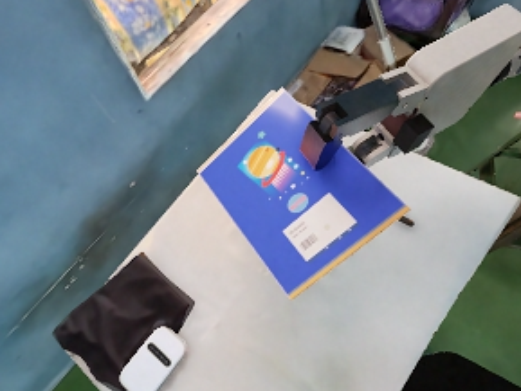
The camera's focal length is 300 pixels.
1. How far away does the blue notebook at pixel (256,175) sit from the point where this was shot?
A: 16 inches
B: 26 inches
A
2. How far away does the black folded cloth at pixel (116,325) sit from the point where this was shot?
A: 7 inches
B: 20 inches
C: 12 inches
B
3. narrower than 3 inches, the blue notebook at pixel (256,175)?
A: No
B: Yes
A
